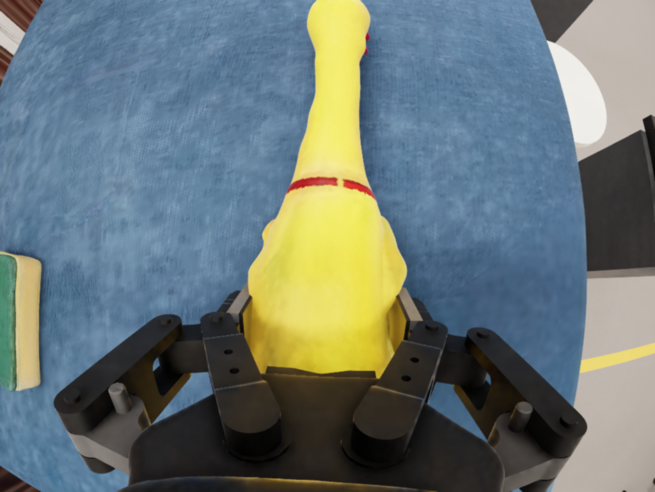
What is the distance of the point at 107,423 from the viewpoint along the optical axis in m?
0.062

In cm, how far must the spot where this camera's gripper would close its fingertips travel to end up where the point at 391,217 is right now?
7.3

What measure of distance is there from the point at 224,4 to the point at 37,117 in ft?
0.682

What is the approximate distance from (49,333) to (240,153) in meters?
0.212

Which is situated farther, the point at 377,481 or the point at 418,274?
the point at 418,274

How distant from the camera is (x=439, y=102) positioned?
0.203 m

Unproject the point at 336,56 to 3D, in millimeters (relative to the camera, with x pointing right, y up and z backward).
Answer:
(4, 98, -148)

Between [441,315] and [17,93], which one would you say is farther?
[17,93]

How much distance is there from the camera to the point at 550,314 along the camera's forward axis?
0.617 ft

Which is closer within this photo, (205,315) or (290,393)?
(290,393)

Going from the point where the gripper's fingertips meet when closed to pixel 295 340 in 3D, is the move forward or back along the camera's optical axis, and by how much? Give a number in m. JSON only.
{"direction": "back", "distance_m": 0.039}

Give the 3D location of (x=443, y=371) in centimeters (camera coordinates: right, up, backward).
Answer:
(4.1, -4.5, -10.5)

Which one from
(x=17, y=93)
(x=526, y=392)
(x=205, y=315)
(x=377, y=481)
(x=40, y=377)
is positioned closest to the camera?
(x=377, y=481)

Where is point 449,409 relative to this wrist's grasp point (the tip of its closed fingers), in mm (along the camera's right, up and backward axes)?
(80, -78, -29)

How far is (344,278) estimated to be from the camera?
0.393 feet

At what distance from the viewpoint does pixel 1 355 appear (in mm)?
153

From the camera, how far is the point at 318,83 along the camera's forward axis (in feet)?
0.502

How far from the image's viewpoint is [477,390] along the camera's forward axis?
10.1 cm

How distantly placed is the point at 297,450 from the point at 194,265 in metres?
0.158

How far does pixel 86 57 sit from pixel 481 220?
0.367 metres

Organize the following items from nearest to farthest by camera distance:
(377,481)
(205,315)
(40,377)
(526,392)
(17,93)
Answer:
(377,481), (526,392), (205,315), (40,377), (17,93)

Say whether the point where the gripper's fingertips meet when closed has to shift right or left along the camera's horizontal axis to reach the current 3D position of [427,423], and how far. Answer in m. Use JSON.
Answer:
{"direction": "right", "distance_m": 0.024}

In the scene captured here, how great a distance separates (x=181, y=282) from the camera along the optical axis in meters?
0.191

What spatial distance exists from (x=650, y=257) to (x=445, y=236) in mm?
237

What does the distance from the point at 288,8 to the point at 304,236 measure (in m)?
0.209

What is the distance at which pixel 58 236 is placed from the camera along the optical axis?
7.65 inches

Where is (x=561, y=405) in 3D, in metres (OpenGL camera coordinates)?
(0.062, -0.042, -0.063)
